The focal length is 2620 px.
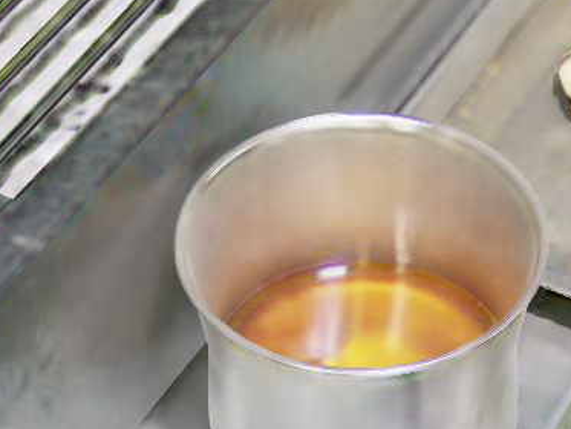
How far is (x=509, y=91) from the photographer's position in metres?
1.180

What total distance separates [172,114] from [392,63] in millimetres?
198

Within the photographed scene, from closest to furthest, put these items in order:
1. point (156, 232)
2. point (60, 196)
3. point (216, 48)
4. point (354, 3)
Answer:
1. point (60, 196)
2. point (216, 48)
3. point (156, 232)
4. point (354, 3)

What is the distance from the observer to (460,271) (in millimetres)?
1053

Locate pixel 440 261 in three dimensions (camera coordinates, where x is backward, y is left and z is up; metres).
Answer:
(-1.057, -0.062, -0.019)

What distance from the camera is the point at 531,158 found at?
1.148m

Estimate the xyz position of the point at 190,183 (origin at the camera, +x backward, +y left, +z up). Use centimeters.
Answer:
(-101.0, 3.7, 1.2)

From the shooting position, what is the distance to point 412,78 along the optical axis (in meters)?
1.158

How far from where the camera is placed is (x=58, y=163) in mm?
896

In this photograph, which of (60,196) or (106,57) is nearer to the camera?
(60,196)

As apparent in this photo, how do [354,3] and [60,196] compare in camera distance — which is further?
[354,3]

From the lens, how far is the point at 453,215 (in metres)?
1.036

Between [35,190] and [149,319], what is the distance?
0.473 feet

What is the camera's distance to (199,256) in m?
1.002

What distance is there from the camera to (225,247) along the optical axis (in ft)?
3.362

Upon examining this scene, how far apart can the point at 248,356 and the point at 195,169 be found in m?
0.094

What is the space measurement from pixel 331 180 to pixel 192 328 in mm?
83
